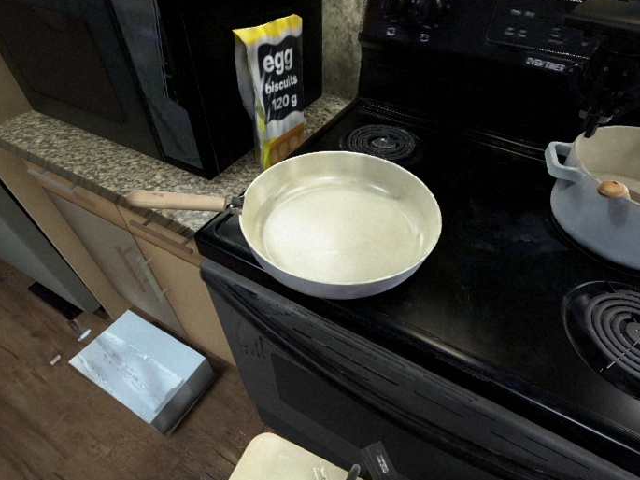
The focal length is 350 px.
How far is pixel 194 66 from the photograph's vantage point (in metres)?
0.608

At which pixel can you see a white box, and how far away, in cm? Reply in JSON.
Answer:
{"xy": [165, 365], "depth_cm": 119.8}

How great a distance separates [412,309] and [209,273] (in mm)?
332

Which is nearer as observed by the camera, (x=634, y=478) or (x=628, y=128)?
(x=634, y=478)

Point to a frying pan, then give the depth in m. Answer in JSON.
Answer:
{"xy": [361, 251], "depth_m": 0.523}

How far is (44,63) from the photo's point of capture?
77.8 centimetres

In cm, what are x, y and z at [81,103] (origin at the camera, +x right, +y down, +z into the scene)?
(-52.9, -30.4, 80.2)

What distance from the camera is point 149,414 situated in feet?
3.571

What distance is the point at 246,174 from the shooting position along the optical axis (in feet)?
2.546

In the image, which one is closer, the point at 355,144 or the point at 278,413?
the point at 355,144

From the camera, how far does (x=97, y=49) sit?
65.9 cm

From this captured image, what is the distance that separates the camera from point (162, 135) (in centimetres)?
72.2

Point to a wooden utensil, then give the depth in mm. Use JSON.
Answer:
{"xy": [614, 188], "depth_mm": 410}

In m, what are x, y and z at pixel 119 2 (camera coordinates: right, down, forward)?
(-0.312, -0.369, 0.563)

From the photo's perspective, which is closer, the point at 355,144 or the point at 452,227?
the point at 452,227

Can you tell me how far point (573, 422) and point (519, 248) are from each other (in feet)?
0.839

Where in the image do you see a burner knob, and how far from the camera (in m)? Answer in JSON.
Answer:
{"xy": [425, 11], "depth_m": 0.675}

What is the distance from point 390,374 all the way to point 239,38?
1.902 feet

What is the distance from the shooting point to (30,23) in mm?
716

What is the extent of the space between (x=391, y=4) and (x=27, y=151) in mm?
869

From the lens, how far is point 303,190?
0.622 metres
